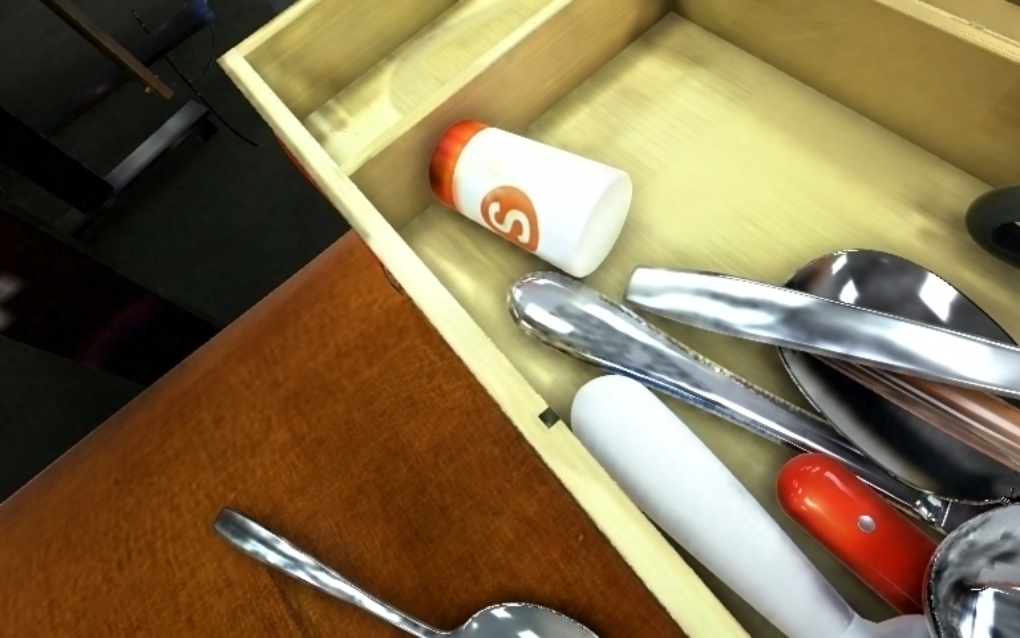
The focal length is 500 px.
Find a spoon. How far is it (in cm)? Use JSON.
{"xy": [515, 625], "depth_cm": 22.2}
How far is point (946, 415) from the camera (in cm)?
10.5
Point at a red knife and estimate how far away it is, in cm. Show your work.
Pixel: (894, 570)
Opposite edges: (837, 559), (887, 501)
Apparent span = sqrt((887 - 837)**2 + (559 - 501)**2) = 77 px
Real span ~ 1.7 cm
Depth = focal length * real span / apparent span = 500 * 1.7 / 77 = 11.0 cm
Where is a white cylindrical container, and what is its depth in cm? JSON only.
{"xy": [567, 193], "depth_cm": 13.4}
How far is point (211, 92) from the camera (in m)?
1.26
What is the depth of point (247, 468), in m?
0.29
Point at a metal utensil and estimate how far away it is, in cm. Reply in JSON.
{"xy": [701, 297], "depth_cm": 13.3}
